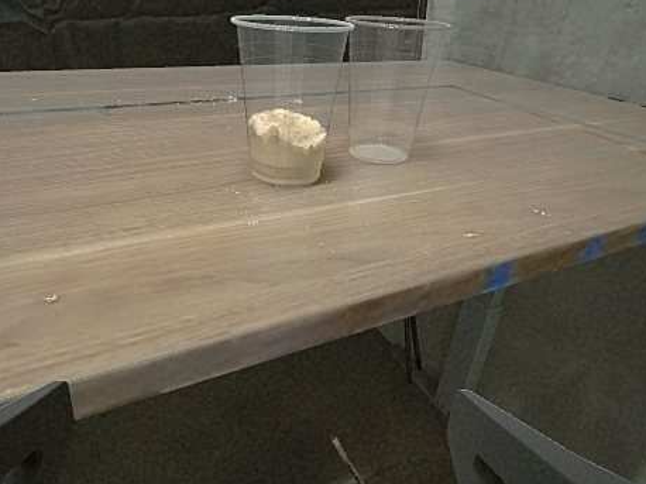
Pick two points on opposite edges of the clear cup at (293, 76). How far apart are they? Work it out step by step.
Real span ≈ 14.5 cm
Edges: (293, 15), (293, 185)
Apparent span = 185 - 15 = 170 px
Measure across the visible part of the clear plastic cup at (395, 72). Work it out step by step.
Real span ≈ 14.4 cm
Edges: (391, 163), (398, 18)
Apparent span = √((398 - 391)² + (163 - 18)²) = 145 px
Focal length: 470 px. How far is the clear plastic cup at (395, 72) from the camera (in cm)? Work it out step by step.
Depth = focal length · real span / apparent span = 470 · 14.4 / 145 = 46.7 cm
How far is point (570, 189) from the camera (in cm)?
43.1
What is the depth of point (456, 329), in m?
1.181
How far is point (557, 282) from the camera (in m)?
0.973
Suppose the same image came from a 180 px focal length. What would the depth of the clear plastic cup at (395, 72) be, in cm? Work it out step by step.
Depth = focal length · real span / apparent span = 180 · 14.4 / 145 = 17.9 cm
